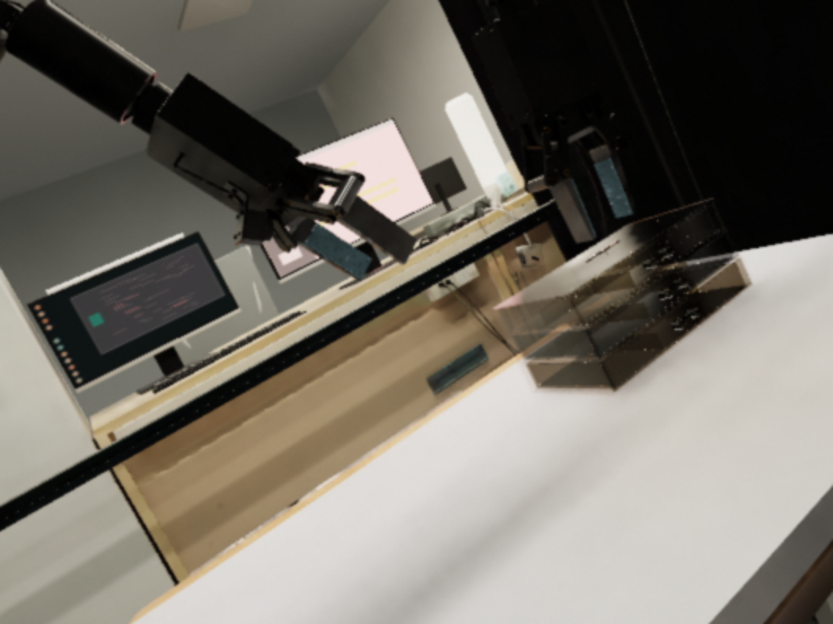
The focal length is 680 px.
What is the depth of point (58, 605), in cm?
144.2
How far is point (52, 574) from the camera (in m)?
1.44
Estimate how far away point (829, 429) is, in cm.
40.6
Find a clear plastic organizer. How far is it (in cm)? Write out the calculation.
Position in the image: (671, 285)
Endpoints: (520, 372), (735, 239)
Size in the image = sqrt((735 - 520)**2 + (372 - 239)**2) = 253 px
Physical size ~ 26.6 cm
Depth = focal length * physical size / size in the image = 680 * 26.6 / 253 = 71.5 cm
